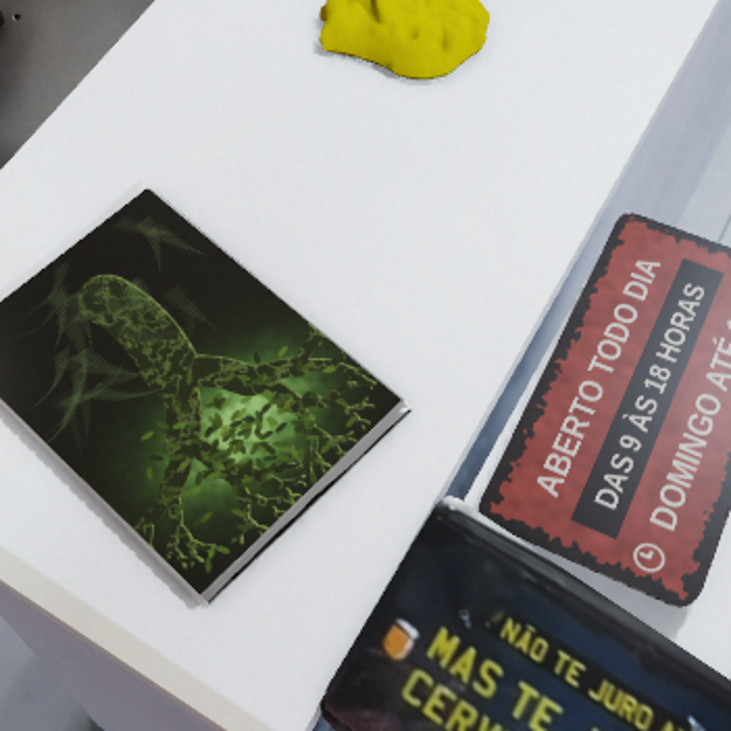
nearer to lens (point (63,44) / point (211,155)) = Point (211,155).
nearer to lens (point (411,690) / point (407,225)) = Point (411,690).
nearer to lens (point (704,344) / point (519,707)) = Point (519,707).
